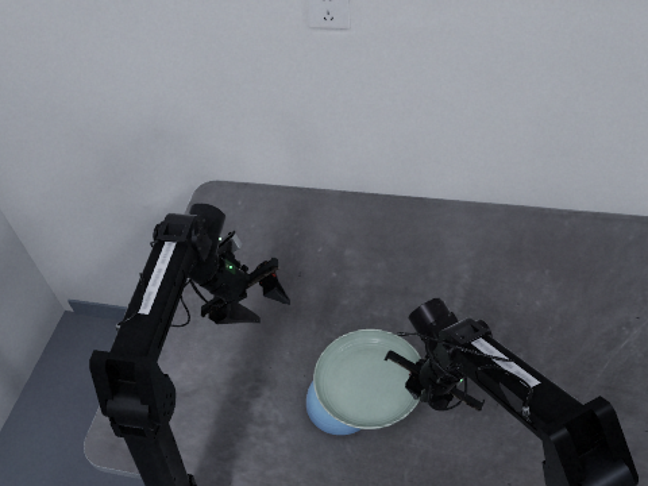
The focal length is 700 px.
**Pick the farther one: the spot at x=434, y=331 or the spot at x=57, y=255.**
spot at x=57, y=255

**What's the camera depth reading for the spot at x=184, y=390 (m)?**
1.37

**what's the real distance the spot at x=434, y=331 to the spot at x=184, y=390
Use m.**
0.57

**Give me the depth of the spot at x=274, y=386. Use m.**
1.36

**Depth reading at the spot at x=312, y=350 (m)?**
1.41

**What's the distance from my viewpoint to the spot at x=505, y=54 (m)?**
1.33

